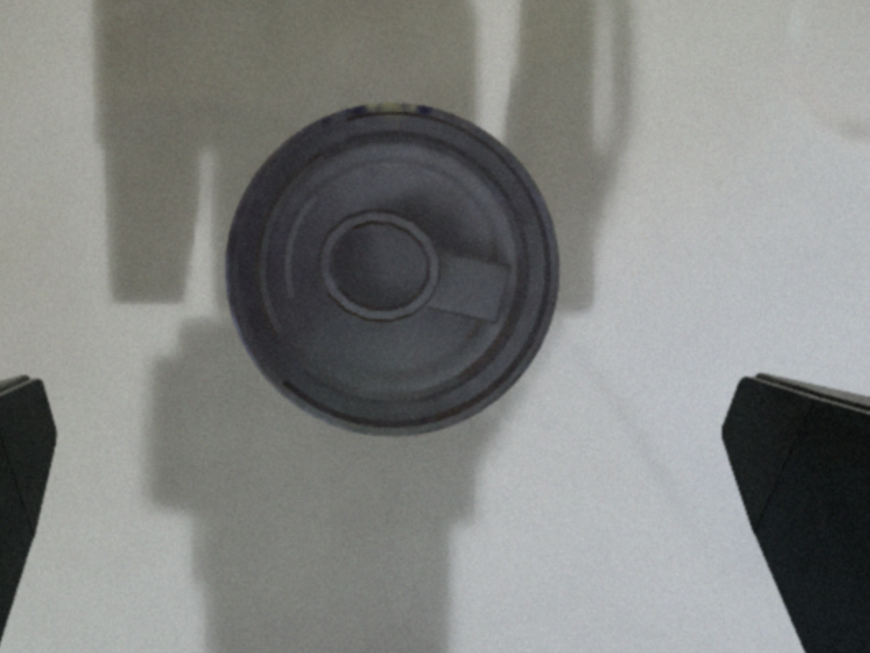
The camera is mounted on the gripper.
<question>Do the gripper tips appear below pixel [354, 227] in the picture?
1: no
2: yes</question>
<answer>2: yes</answer>
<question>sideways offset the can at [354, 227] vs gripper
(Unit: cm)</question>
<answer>0.4cm left</answer>
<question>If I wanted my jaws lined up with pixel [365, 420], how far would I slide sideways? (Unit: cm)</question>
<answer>0.2cm left</answer>
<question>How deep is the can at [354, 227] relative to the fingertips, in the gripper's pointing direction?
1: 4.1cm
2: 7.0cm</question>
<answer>1: 4.1cm</answer>
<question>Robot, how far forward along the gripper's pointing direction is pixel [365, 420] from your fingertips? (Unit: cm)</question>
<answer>2.3cm</answer>
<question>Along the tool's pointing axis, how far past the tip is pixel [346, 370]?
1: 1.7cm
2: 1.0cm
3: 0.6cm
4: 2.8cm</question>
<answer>4: 2.8cm</answer>
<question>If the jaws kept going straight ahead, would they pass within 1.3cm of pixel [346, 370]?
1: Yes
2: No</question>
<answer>2: No</answer>
